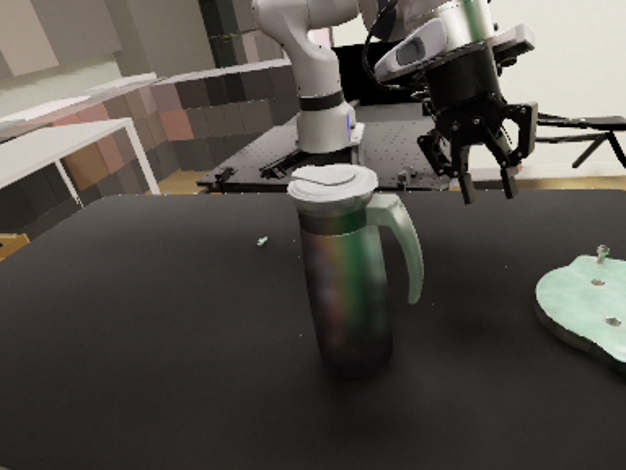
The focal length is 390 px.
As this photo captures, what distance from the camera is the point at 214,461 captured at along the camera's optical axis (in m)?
0.407

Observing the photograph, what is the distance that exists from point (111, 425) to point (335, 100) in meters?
0.814

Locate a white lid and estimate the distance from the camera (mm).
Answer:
[362, 180], 368 mm

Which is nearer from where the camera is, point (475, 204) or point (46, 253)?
point (475, 204)

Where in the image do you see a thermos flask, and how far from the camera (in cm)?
(357,330), 42.5 cm

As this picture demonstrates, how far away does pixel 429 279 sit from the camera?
59.7 cm

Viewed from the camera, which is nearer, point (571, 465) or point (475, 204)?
point (571, 465)

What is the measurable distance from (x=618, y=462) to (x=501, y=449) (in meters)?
0.093

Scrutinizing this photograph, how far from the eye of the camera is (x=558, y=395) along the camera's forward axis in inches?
16.21

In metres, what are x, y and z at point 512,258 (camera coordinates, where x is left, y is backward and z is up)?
(-0.303, -0.609, -0.036)

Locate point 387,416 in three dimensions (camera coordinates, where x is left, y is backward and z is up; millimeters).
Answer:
(-78, -420, -193)

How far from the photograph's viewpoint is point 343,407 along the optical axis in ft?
1.435

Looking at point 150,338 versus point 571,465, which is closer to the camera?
point 571,465

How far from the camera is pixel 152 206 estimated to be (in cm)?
102.0

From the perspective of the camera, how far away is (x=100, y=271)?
30.55 inches

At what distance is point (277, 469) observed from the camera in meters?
0.390

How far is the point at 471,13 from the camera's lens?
41.0 centimetres

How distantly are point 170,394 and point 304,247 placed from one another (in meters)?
0.266

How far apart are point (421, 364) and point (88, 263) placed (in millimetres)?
696
